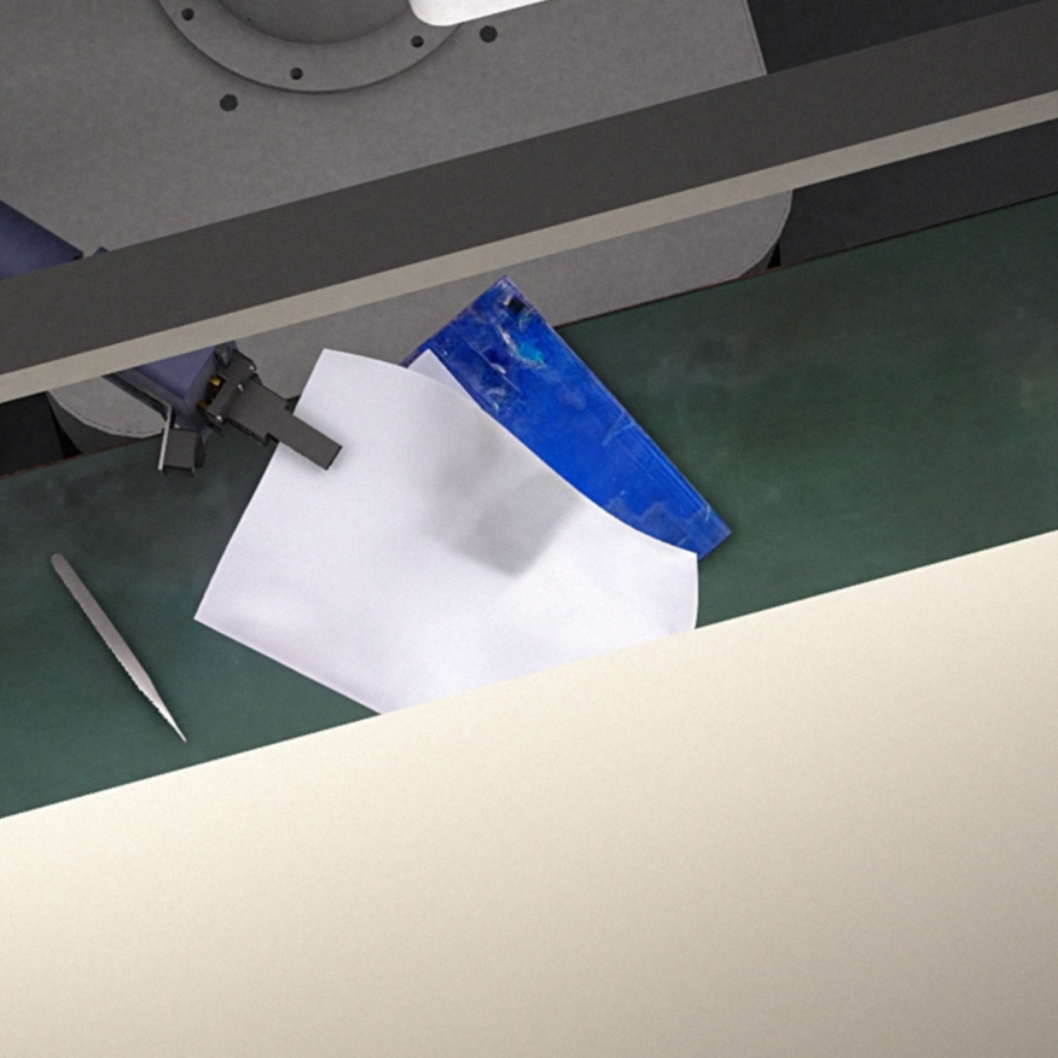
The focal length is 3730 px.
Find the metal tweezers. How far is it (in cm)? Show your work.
Location: (74, 581)
Opposite edges: (53, 555), (185, 740)
Size in pixels = sqrt((185 - 53)**2 + (740 - 555)**2) = 227 px
True size ~ 13.5 cm
Distance from the camera = focal length * true size / size in pixels = 3730 * 13.5 / 227 = 221.8 cm
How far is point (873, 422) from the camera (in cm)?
219.7
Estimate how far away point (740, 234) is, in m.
2.575
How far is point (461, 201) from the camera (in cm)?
133.6
